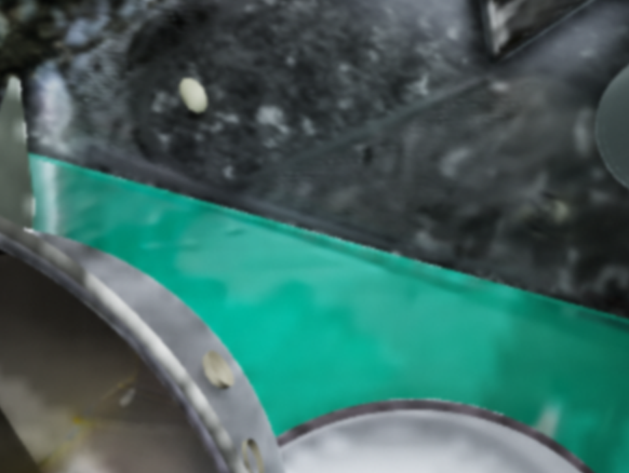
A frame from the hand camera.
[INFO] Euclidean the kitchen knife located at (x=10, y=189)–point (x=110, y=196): 0.041 m
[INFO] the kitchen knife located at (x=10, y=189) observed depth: 0.204 m
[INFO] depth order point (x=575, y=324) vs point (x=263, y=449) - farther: point (x=575, y=324)
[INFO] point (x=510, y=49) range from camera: 0.216 m
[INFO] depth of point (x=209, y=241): 0.211 m
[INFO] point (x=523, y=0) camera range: 0.216 m
